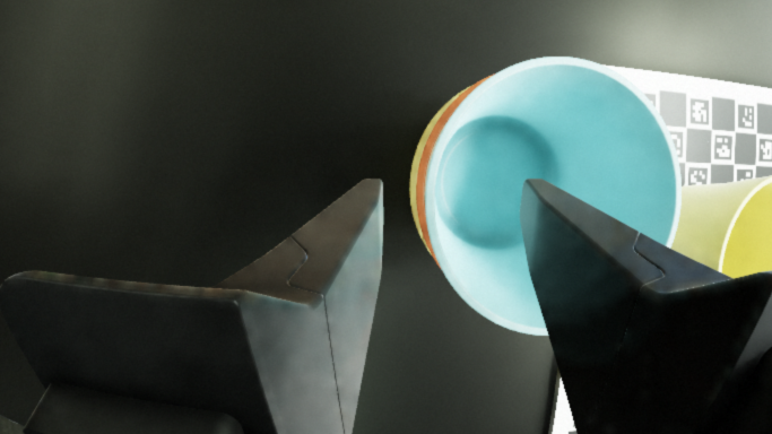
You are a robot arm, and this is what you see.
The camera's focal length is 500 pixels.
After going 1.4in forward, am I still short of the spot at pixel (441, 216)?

yes

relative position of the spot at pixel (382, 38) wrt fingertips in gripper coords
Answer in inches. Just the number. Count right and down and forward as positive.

(-1, 0, 6)

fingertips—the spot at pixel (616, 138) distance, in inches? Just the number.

3

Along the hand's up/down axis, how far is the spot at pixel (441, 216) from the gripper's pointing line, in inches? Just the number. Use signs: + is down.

2

